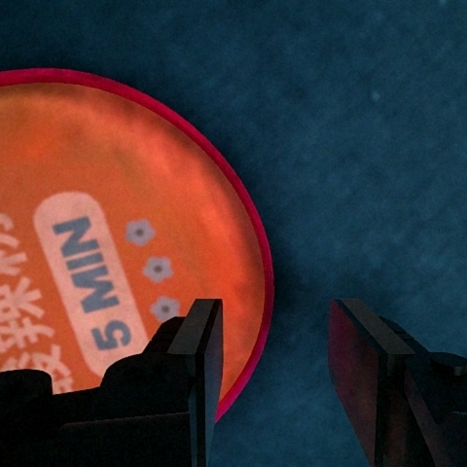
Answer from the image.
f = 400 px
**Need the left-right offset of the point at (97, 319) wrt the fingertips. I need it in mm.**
Left: 49 mm

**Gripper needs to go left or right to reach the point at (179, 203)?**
Left

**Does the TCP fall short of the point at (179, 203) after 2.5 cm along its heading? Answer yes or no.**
No

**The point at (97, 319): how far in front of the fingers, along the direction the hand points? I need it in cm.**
1 cm

